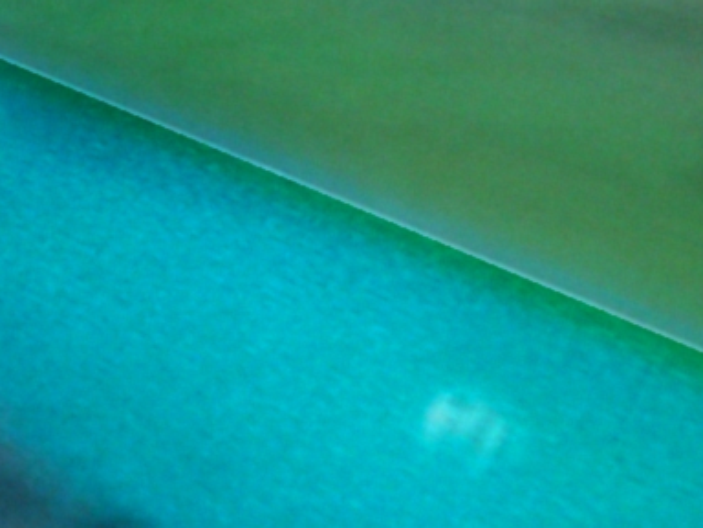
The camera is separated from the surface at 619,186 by 0.279 meters.
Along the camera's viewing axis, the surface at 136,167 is 0.301 meters out.
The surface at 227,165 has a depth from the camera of 0.297 meters.
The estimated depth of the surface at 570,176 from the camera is 0.282 meters.
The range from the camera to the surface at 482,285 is 0.265 meters.
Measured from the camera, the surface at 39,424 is 0.255 meters away.
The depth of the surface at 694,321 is 0.253 meters.
